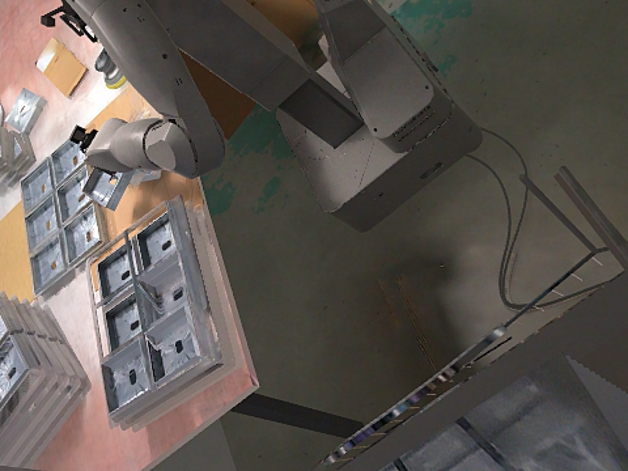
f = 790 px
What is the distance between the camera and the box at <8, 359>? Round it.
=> around 7 feet
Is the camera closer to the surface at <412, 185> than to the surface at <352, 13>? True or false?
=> false
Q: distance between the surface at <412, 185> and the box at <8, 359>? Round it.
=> around 4 feet
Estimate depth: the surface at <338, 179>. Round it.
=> around 8 feet
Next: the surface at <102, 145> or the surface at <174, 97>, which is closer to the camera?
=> the surface at <174, 97>
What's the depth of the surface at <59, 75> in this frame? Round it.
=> around 8 feet
